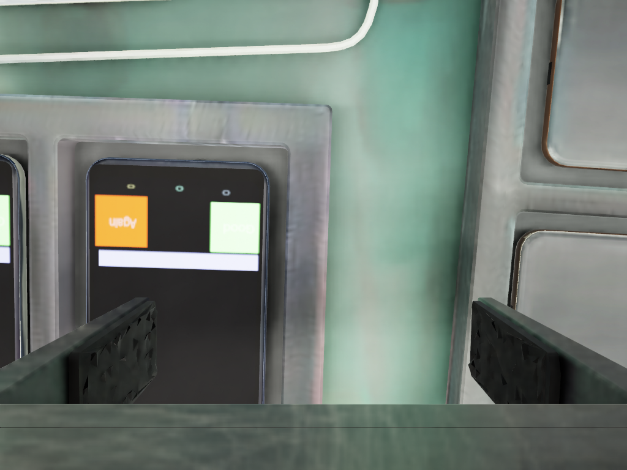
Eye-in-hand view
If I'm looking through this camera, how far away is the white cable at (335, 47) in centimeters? 22.0
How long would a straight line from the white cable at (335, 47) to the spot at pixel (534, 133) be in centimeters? 8.9
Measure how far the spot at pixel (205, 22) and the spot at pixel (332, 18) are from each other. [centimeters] 5.3
